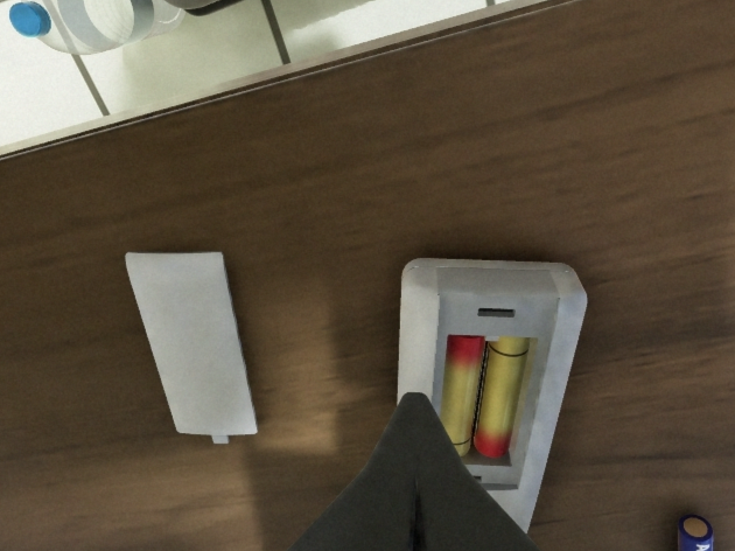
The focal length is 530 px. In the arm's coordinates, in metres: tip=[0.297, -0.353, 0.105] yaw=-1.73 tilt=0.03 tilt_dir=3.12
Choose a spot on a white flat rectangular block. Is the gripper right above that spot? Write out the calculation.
White flat rectangular block: pixel (194, 285)
Spot straight below the gripper: (414, 353)
Error right in the picture ≈ -0.059 m
Error up in the picture ≈ 0.010 m
Picture right, in the arm's axes = (cos(yaw), sin(yaw)) = (cos(-1.73), sin(-1.73)) = (-0.159, -0.987)
Picture up, in the arm's axes = (-sin(yaw), cos(yaw)) = (0.987, -0.159)
Move = error right * picture right + error up * picture up = -0.059 * (-0.159, -0.987) + 0.010 * (0.987, -0.159) = (0.019, 0.057) m
New position = tip + move = (0.297, -0.353) + (0.019, 0.057) = (0.316, -0.296) m
Distance to move = sqrt(0.019^2 + 0.057^2) = 0.060 m
Lined up (within 0.02 m)? 0.060 >= 0.02, so no
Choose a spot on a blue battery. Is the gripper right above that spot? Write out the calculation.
Blue battery: pixel (697, 549)
Spot straight below the gripper: (414, 353)
Error right in the picture ≈ 0.095 m
Error up in the picture ≈ -0.087 m
Picture right, in the arm's axes = (cos(yaw), sin(yaw)) = (cos(-1.73), sin(-1.73)) = (-0.159, -0.987)
Picture up, in the arm's axes = (-sin(yaw), cos(yaw)) = (0.987, -0.159)
Move = error right * picture right + error up * picture up = 0.095 * (-0.159, -0.987) + (-0.087) * (0.987, -0.159) = (-0.101, -0.080) m
New position = tip + move = (0.297, -0.353) + (-0.101, -0.080) = (0.196, -0.433) m
Distance to move = sqrt((-0.101)^2 + (-0.080)^2) = 0.129 m
Lined up (within 0.02 m)? 0.129 >= 0.02, so no
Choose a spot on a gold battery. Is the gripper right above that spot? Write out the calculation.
Gold battery: pixel (491, 431)
Spot straight below the gripper: (414, 353)
Error right in the picture ≈ 0.021 m
Error up in the picture ≈ -0.027 m
Picture right, in the arm's axes = (cos(yaw), sin(yaw)) = (cos(-1.73), sin(-1.73)) = (-0.159, -0.987)
Picture up, in the arm's axes = (-sin(yaw), cos(yaw)) = (0.987, -0.159)
Move = error right * picture right + error up * picture up = 0.021 * (-0.159, -0.987) + (-0.027) * (0.987, -0.159) = (-0.030, -0.016) m
New position = tip + move = (0.297, -0.353) + (-0.030, -0.016) = (0.267, -0.369) m
Distance to move = sqrt((-0.030)^2 + (-0.016)^2) = 0.034 m
Lined up (within 0.02 m)? 0.034 >= 0.02, so no
